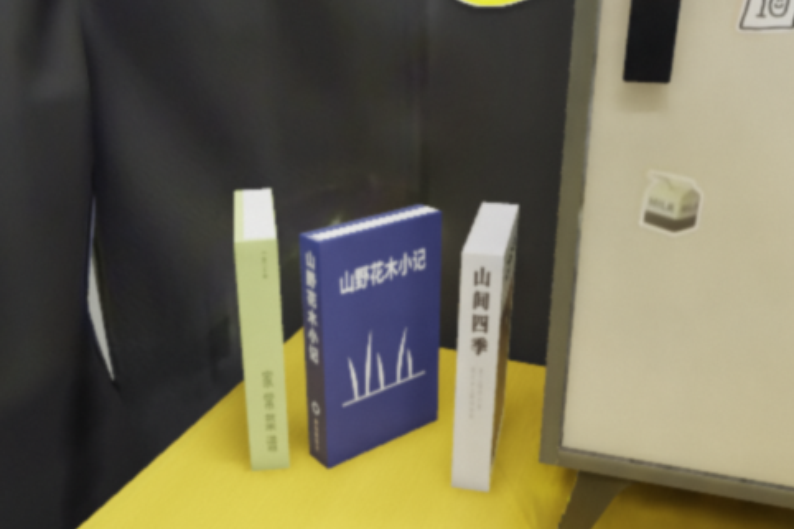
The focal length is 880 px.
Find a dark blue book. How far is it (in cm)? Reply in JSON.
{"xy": [368, 368], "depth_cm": 92.3}
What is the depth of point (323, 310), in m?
0.863
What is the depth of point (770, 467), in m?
0.681
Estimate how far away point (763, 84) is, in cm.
58.0
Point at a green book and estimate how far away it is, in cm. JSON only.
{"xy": [261, 290], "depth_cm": 85.2}
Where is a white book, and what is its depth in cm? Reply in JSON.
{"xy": [486, 416], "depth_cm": 85.8}
